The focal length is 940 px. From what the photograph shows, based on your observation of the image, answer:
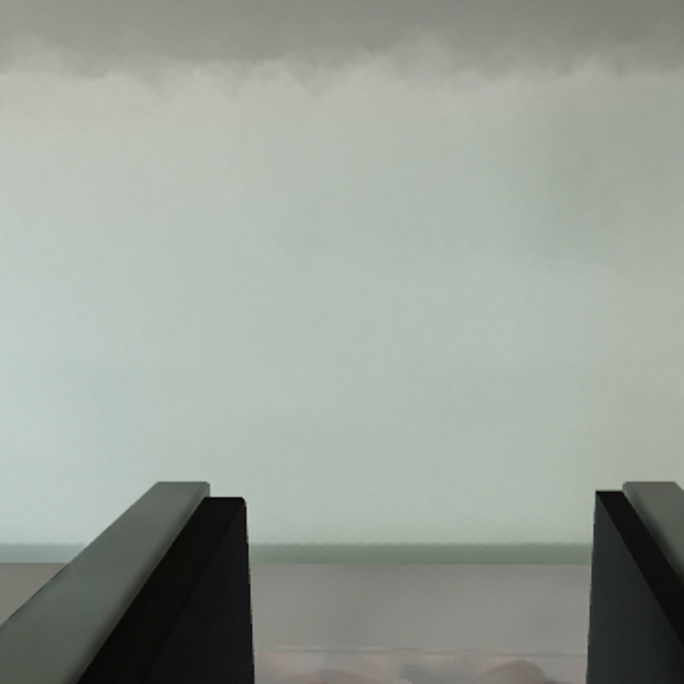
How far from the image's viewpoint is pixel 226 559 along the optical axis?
64 millimetres

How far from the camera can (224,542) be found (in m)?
0.064

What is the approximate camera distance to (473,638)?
0.142 meters

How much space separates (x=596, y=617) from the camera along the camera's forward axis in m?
0.067

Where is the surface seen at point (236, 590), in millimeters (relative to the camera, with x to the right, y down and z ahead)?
(-8, 18, 67)

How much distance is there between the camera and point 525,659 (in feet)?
0.454

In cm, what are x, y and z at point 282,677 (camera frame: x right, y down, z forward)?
(-1.0, 5.5, 15.0)

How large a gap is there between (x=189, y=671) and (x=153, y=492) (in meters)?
0.019

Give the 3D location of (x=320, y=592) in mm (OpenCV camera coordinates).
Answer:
(-4, 43, 158)

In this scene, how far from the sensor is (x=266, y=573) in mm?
165

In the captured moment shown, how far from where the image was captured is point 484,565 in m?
0.158

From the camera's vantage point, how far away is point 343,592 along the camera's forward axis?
0.157 metres

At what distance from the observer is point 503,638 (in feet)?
0.464
